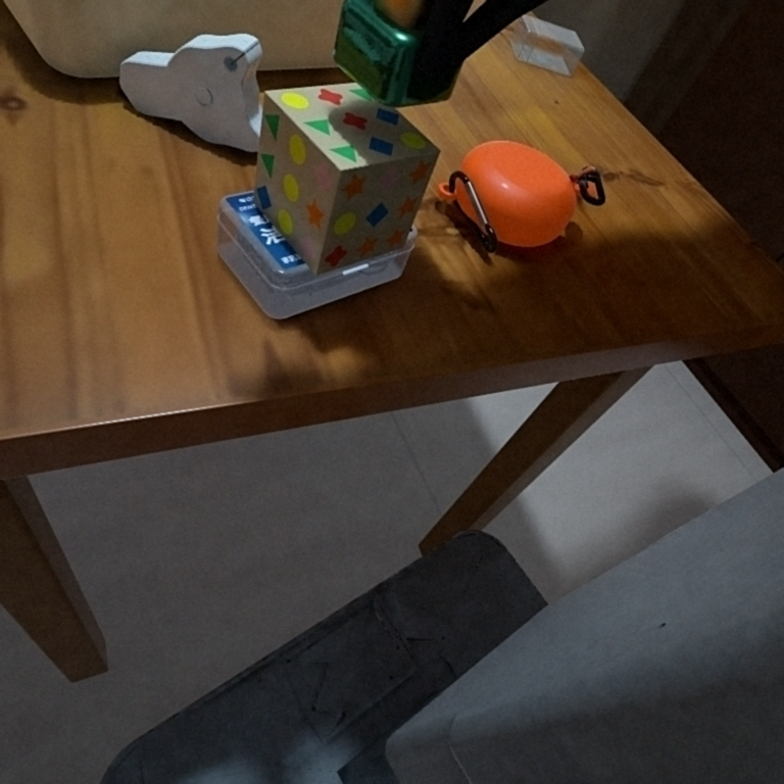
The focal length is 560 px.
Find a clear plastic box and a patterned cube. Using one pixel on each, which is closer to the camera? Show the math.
Clear plastic box: at (559, 45), depth ≈ 55.2 cm
Patterned cube: at (353, 180), depth ≈ 22.1 cm
Comparison: 22.1 < 55.2
Closer to the camera: patterned cube
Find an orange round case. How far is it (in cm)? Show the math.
Position in the image: (490, 199)
Edges: (484, 143), (561, 233)
Apparent size = √((561 − 484)² + (233 − 143)²) = 118 px
Real size ≈ 7.7 cm
Distance from the camera = focal length × real size / apparent size = 560 × 7.7 / 118 = 36.5 cm
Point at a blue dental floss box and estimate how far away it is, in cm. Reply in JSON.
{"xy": [266, 258], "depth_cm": 25.2}
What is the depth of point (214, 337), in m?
0.257
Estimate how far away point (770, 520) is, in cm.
18.0
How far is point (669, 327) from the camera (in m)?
0.366
